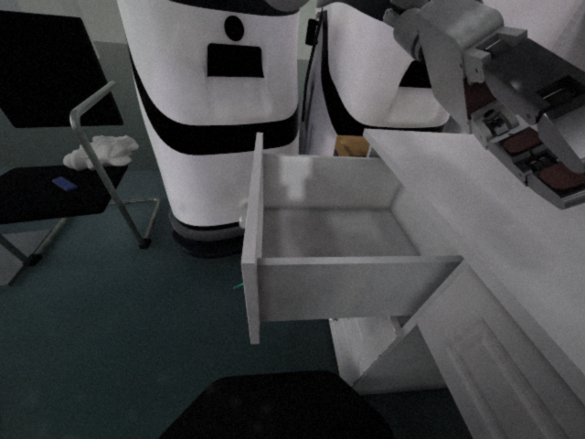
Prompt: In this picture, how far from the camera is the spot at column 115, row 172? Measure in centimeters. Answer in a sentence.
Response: I'd estimate 108.5 centimeters.

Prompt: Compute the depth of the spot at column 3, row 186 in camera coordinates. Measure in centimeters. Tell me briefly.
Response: About 94.4 centimeters.

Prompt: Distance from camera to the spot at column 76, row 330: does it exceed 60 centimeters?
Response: Yes

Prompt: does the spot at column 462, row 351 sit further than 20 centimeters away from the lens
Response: Yes

